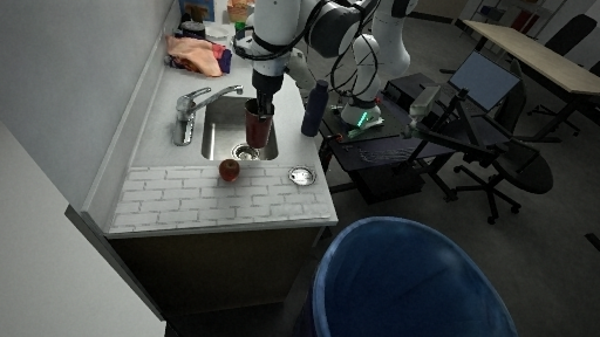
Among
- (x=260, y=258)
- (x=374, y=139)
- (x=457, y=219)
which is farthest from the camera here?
(x=457, y=219)

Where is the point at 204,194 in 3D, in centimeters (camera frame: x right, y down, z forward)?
(-27.9, 7.7, 74.9)

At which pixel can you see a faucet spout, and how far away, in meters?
(202, 104), 0.905 meters

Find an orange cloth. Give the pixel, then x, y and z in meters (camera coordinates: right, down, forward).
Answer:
[205, 62], at (-0.427, -0.479, 1.160)

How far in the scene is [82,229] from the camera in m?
0.592

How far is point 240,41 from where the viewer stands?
581 mm

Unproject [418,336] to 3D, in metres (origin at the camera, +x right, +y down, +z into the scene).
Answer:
(0.461, 0.652, 0.994)

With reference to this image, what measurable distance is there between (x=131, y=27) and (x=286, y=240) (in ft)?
2.841

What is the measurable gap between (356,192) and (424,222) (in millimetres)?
558

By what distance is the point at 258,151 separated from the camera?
3.722 feet

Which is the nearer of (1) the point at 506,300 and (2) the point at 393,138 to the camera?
(2) the point at 393,138

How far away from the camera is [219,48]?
1292mm

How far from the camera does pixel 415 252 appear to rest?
0.912m

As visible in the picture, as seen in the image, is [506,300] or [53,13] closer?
[53,13]

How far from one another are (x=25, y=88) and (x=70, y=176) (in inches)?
7.30

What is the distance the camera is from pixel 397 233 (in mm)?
893

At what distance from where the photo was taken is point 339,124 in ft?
4.329

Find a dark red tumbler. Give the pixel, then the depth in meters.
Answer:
(259,132), 0.775 meters

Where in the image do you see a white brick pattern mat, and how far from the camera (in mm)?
(189,193), 742 mm

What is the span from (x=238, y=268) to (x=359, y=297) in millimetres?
590

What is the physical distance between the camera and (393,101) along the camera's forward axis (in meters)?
1.592

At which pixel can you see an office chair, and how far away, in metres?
(518, 170), 1.782 metres
